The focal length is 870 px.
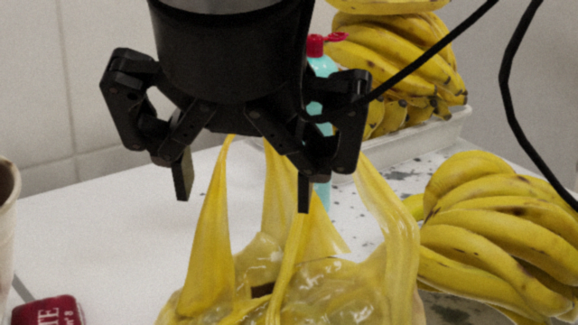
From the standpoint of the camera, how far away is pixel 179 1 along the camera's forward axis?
1.191 ft

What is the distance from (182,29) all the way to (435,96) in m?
0.875

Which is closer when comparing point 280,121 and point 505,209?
point 280,121

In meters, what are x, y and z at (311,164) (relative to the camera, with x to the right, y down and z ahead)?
(0.012, 0.001, 0.482)

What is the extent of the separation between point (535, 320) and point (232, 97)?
525 millimetres

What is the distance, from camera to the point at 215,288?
71.8 cm

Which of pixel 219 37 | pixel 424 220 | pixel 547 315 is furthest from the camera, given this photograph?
pixel 424 220

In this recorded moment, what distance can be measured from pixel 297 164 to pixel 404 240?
247 millimetres

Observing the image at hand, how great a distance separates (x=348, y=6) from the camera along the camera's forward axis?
113.4 centimetres

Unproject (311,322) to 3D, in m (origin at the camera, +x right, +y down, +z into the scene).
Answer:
(0.018, 0.127, 0.691)

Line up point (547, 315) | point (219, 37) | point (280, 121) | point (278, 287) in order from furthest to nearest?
1. point (547, 315)
2. point (278, 287)
3. point (280, 121)
4. point (219, 37)

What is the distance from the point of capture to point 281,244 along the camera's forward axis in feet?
2.484

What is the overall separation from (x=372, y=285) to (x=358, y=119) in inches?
11.71

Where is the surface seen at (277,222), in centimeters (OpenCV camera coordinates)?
(-1.0, 5.2, 76.1)

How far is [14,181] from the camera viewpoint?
0.819 meters

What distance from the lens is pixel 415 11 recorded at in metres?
1.152

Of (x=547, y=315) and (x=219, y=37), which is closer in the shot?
(x=219, y=37)

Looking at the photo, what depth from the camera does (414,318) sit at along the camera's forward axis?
709 millimetres

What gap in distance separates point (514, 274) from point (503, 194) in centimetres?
10.4

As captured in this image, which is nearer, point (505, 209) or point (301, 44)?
point (301, 44)

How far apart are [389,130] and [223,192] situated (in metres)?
0.490

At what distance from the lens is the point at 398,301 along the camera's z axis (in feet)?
2.287

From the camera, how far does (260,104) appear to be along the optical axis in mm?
447
